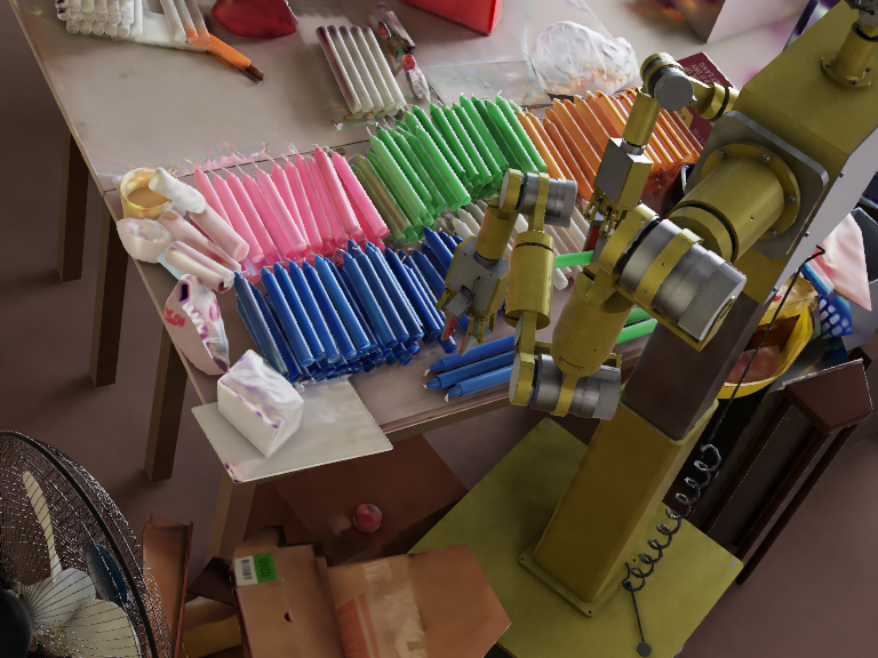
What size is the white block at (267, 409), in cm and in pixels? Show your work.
True size ≈ 13.9 cm
Opposite edges: (228, 371), (291, 433)
Size in the image = √((291 - 228)² + (433 - 371)²) = 88 px
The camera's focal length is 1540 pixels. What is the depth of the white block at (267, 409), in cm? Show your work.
Depth = focal length · true size / size in the image = 1540 · 13.9 / 88 = 243.2 cm
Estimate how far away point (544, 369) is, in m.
2.104
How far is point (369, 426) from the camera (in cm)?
247.9
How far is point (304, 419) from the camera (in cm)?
245.9
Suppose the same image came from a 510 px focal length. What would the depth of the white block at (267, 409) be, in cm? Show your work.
Depth = focal length · true size / size in the image = 510 · 13.9 / 88 = 80.6 cm
